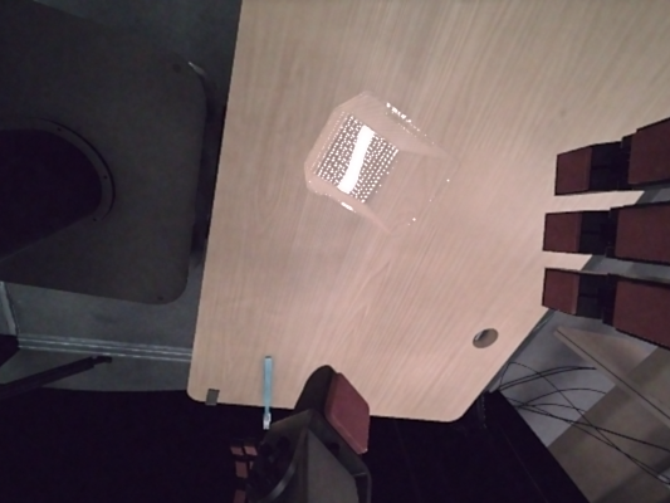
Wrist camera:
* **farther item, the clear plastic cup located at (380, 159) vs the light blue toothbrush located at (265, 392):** The light blue toothbrush.
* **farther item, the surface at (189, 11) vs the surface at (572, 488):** The surface at (572, 488).
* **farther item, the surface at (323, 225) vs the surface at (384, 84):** The surface at (323, 225).
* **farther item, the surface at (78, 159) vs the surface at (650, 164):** The surface at (78, 159).
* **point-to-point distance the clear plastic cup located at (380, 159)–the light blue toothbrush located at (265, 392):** 17.6 in.
